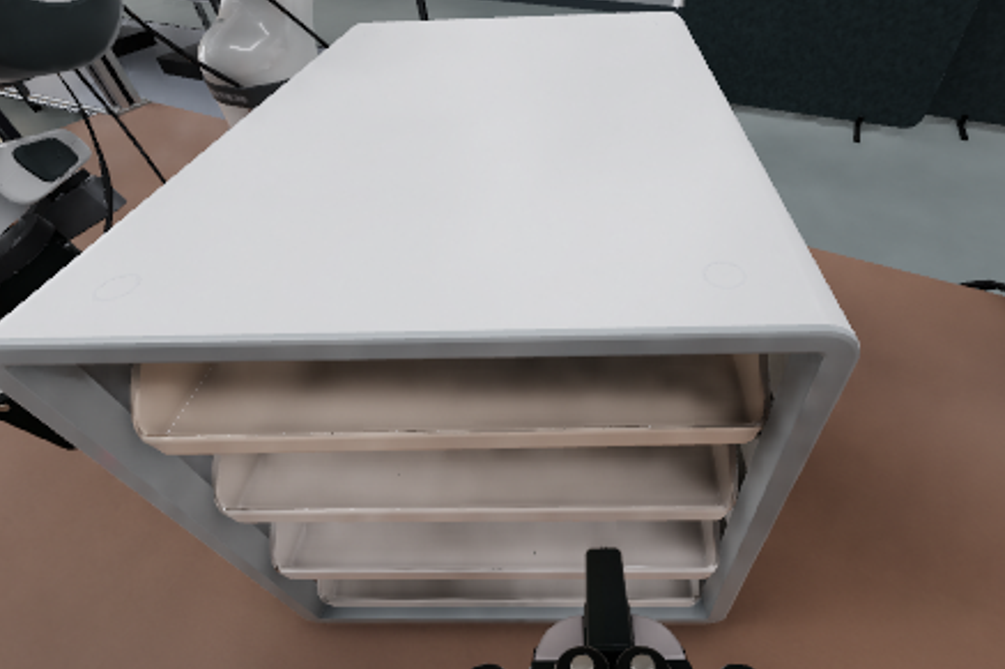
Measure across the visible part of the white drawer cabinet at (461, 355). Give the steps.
Real span ≈ 40.7 cm
Edges: (255, 108), (684, 622)
Apparent span = √((684 − 255)² + (622 − 108)²) = 670 px
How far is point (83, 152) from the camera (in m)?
0.33
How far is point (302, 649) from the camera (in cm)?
34.6
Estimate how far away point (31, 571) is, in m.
0.39
